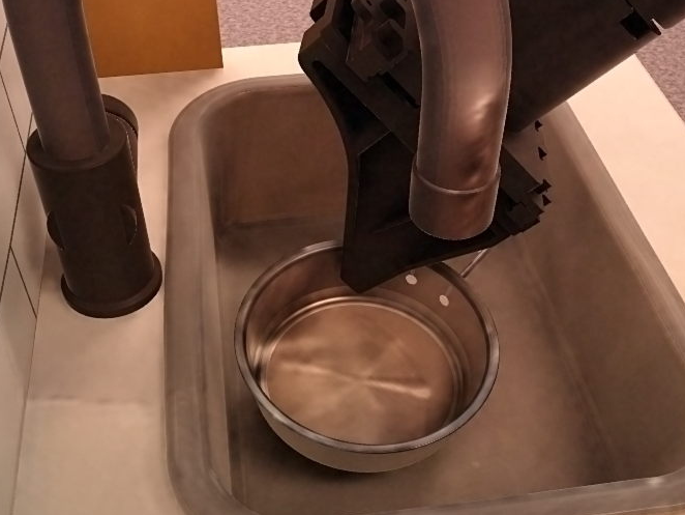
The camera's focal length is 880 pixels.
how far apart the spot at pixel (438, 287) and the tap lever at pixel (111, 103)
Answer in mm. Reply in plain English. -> The actual distance between the spot at pixel (438, 287) and the tap lever at pixel (111, 103) is close to 148 mm.
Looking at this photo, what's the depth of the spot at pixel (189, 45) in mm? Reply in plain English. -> The spot at pixel (189, 45) appears at a camera distance of 418 mm.
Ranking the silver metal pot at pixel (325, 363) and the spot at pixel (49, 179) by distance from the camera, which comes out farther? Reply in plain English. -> Between the silver metal pot at pixel (325, 363) and the spot at pixel (49, 179), the one lying at greater depth is the silver metal pot at pixel (325, 363).
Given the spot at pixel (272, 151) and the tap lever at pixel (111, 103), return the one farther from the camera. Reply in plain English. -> Of the pair the spot at pixel (272, 151) and the tap lever at pixel (111, 103), the one farther out is the spot at pixel (272, 151).
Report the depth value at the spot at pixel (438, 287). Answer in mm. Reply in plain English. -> From the look of it, the spot at pixel (438, 287) is 361 mm from the camera.
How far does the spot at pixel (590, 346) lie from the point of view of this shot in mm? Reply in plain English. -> Along the camera's viewing axis, the spot at pixel (590, 346) is 363 mm out.
